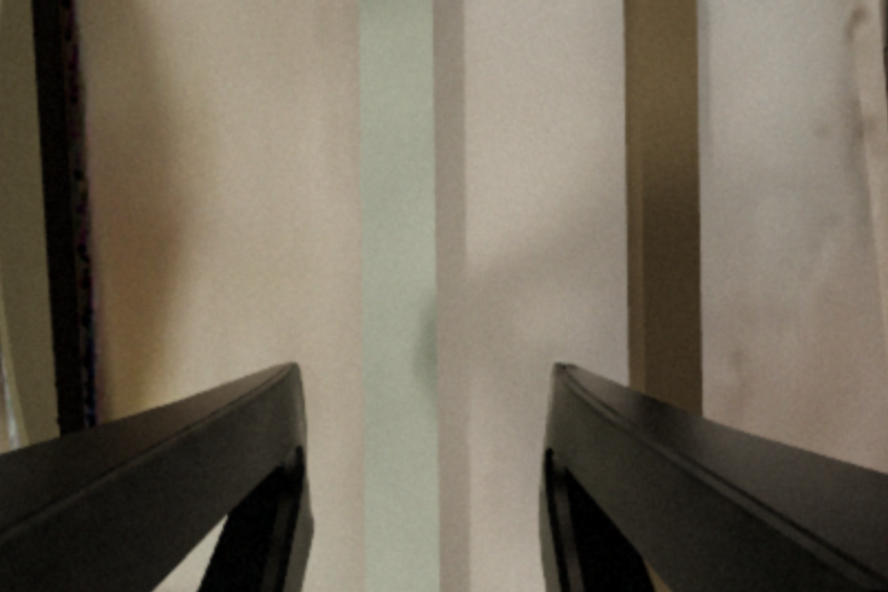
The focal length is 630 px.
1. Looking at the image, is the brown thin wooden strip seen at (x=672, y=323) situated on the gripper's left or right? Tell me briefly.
Should be right.
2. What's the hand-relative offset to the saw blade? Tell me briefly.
That's 7 centimetres to the left, 3 centimetres up and 5 centimetres forward.
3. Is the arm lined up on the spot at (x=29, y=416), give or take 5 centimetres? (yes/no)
no
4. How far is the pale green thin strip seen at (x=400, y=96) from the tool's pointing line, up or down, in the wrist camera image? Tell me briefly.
Should be 3 centimetres up.
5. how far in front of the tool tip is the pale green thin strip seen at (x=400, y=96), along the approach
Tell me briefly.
The pale green thin strip seen at (x=400, y=96) is 5 centimetres ahead.
